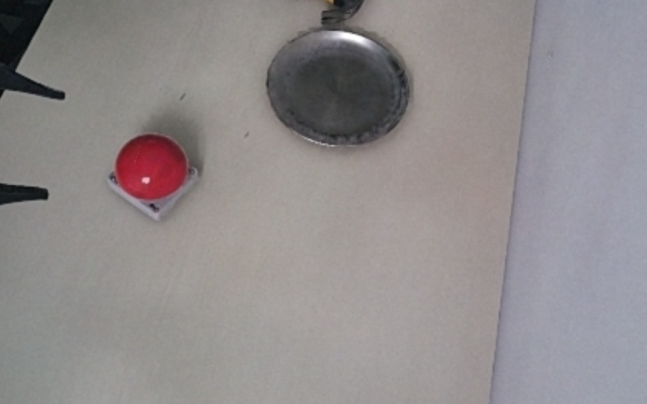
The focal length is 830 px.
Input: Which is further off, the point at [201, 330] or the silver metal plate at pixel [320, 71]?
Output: silver metal plate at pixel [320, 71]
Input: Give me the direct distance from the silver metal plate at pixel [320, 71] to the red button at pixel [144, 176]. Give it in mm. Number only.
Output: 319
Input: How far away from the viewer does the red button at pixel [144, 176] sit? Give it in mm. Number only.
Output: 1012
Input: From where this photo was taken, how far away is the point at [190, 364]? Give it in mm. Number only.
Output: 979
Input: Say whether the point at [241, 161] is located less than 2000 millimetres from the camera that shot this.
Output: Yes.
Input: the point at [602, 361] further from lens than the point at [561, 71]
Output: No.
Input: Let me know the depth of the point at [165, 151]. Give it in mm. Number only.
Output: 1025
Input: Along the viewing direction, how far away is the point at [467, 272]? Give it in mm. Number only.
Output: 1065
